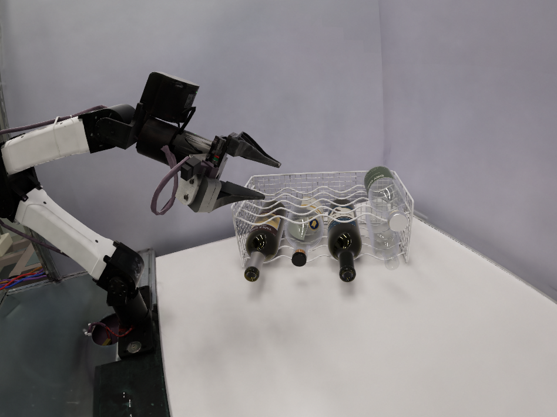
Which object has the greater depth, pixel (195, 288) or pixel (408, 408)? Tell me briefly.
Answer: Looks like pixel (195, 288).
Which object has the greater depth, pixel (430, 253) or pixel (188, 158)? Tell me briefly.
Answer: Looks like pixel (430, 253).
Which object has the greater depth, pixel (341, 269) or the white wine rack near (233, 216)? Tell me briefly.
Answer: Looks like the white wine rack near (233, 216).
